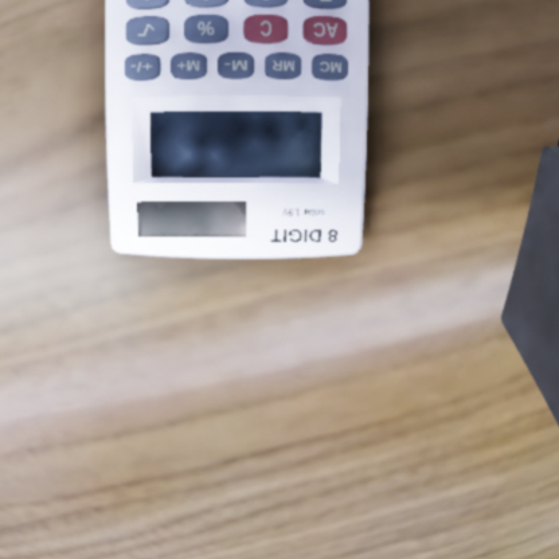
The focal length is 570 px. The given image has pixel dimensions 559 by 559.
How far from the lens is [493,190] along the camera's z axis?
5.06 inches

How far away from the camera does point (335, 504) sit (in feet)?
0.50

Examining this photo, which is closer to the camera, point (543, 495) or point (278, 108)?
point (278, 108)

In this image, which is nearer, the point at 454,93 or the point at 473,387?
the point at 454,93

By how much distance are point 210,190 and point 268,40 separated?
0.03m

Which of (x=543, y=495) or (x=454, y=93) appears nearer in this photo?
(x=454, y=93)

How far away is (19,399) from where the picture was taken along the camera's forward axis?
139 mm

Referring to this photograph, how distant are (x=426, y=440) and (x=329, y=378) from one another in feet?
0.11

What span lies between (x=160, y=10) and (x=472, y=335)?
0.11m

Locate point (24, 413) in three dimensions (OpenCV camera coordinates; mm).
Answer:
(-68, 37, 140)

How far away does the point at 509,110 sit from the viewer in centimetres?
12.3

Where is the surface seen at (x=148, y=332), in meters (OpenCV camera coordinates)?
(-0.031, 0.013, 0.134)

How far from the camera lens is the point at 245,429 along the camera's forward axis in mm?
144

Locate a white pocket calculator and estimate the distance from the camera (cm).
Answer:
(221, 110), 11.3 cm

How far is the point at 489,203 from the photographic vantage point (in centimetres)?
12.9

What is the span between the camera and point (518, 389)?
146mm

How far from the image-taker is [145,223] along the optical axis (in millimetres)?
119

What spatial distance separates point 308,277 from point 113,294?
0.05 meters
